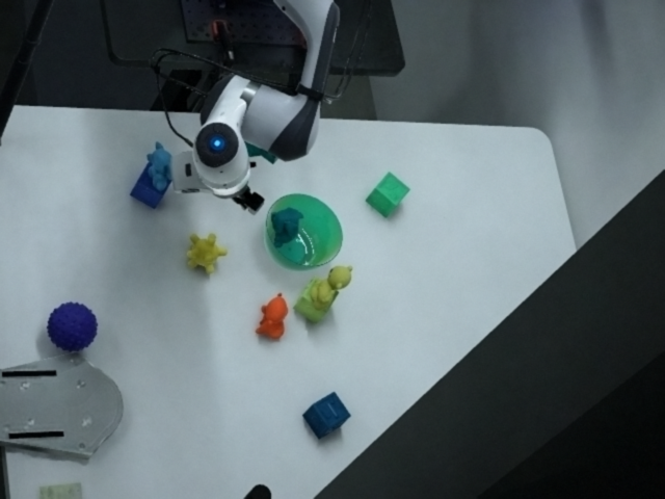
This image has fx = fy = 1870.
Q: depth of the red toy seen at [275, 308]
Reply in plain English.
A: That's 3.37 meters.
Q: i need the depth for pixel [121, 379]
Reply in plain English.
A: The camera is 3.28 meters from pixel [121, 379].
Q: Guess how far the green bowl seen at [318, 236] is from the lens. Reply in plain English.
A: I'd say 3.54 meters.
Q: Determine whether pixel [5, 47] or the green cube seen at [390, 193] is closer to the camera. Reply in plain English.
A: I'd say the green cube seen at [390, 193].
